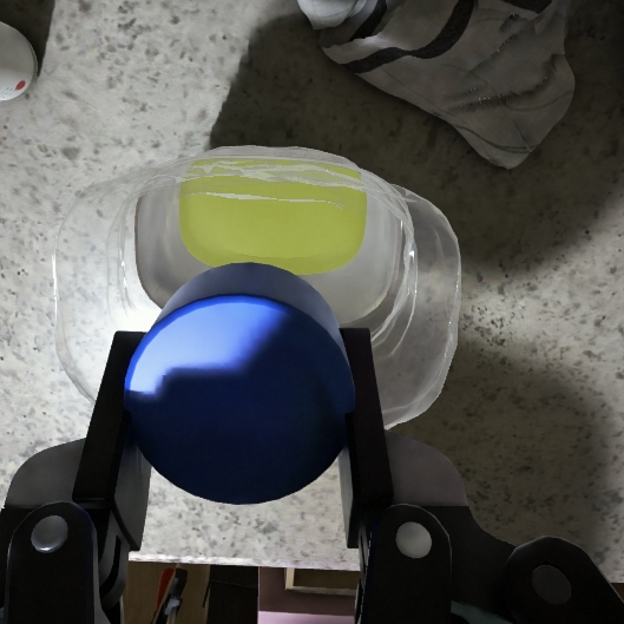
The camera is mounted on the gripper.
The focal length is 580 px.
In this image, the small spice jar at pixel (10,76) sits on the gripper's left.
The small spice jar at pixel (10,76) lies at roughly 330 millimeters from the camera.
